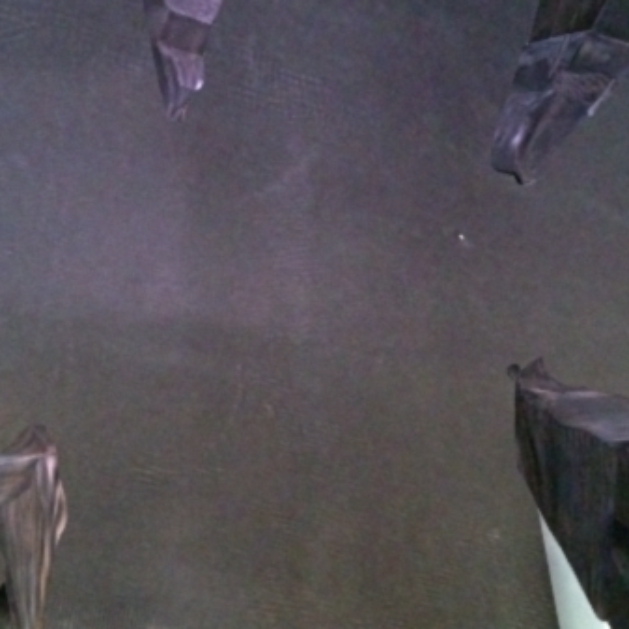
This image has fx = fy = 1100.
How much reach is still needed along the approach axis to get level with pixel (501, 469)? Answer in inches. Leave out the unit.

5.4

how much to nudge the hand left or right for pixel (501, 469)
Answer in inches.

3.3 right

